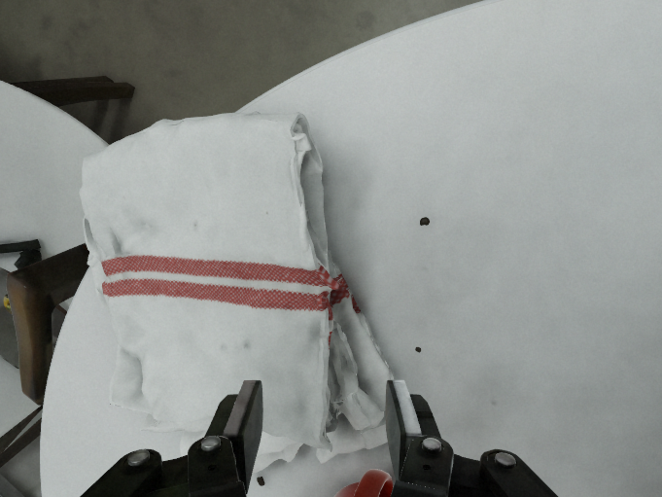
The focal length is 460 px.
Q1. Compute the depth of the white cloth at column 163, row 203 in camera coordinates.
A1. The depth is 0.251 m.

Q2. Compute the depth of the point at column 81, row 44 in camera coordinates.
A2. The depth is 1.223 m.

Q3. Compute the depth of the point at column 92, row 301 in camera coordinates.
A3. The depth is 0.345 m.

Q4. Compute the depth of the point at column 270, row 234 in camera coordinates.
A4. The depth is 0.219 m.

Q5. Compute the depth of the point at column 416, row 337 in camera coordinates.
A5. The depth is 0.251 m.

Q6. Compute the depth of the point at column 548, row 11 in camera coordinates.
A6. The depth is 0.194 m.

